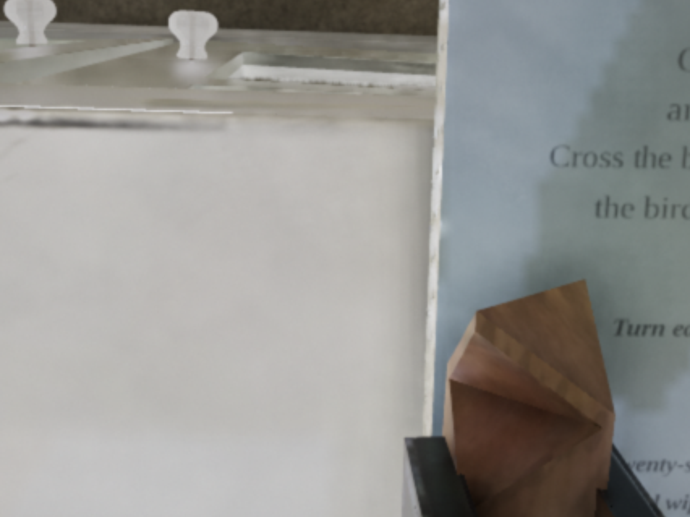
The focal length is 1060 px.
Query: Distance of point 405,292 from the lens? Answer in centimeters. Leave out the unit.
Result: 19.8
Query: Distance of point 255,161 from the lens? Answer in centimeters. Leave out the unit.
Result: 19.2
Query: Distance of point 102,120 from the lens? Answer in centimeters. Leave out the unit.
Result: 19.0
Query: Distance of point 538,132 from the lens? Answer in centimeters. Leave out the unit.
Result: 17.7
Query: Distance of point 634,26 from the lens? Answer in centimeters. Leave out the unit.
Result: 17.3
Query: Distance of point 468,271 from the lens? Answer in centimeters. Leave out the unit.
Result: 18.2
